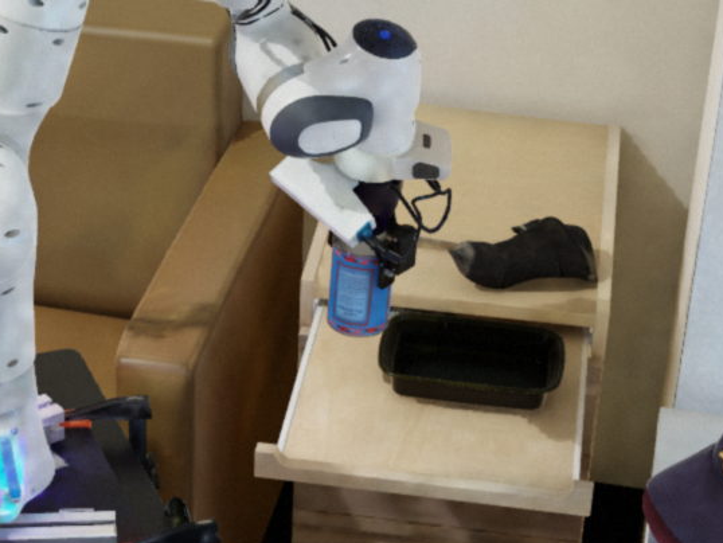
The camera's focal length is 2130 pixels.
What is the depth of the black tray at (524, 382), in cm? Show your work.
Actual size ≈ 22.5 cm
Edge pixels: (377, 350), (564, 371)
Size in pixels = √((564 − 377)² + (371 − 350)²) = 188 px
Distance from the camera = focal length × actual size / size in pixels = 2130 × 22.5 / 188 = 254.9 cm
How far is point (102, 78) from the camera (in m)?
3.08
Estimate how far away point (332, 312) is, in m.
2.52
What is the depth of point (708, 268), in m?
2.33
